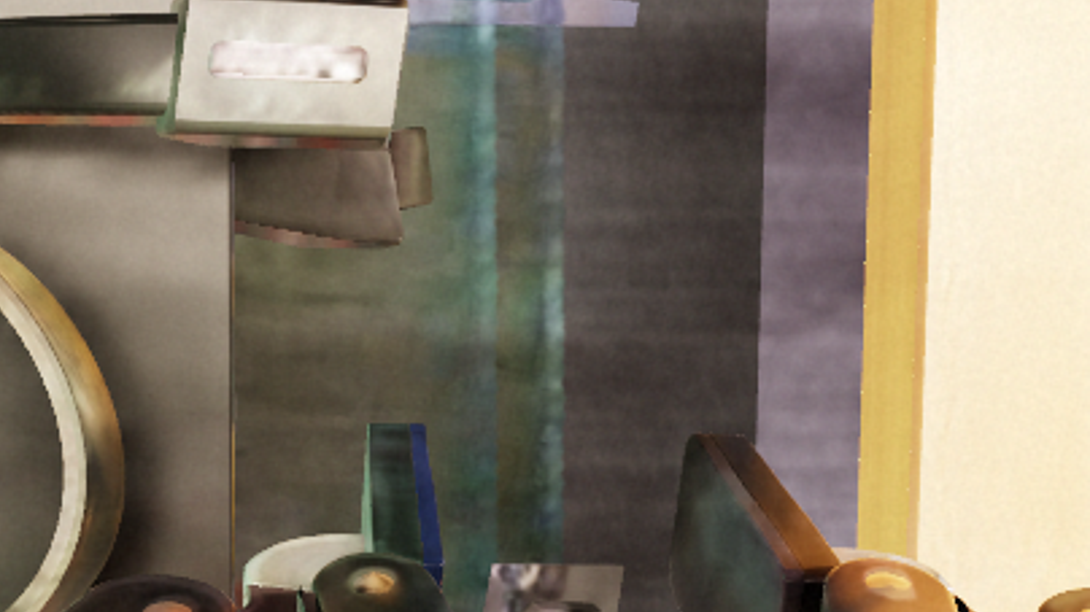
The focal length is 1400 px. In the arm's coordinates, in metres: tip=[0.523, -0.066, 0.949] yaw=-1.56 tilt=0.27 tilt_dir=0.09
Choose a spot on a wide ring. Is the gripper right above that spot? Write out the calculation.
Wide ring: pixel (82, 537)
Where the gripper would land: (363, 298)
Error right in the picture ≈ -0.068 m
Error up in the picture ≈ -0.016 m
Picture right, in the arm's axes = (cos(yaw), sin(yaw)) = (cos(-1.56), sin(-1.56)) = (0.011, -1.000)
Picture up, in the arm's axes = (-sin(yaw), cos(yaw)) = (1.000, 0.011)
Move = error right × picture right + error up × picture up = -0.068 × (0.011, -1.000) + (-0.016) × (1.000, 0.011) = (-0.017, 0.068) m
Goal = tip + move = (0.523, -0.066) + (-0.017, 0.068) = (0.506, 0.002) m
Distance to move = √((-0.017)² + 0.068²) = 0.070 m
Lined up (within 0.02 m)? 0.070 ≥ 0.02, so no
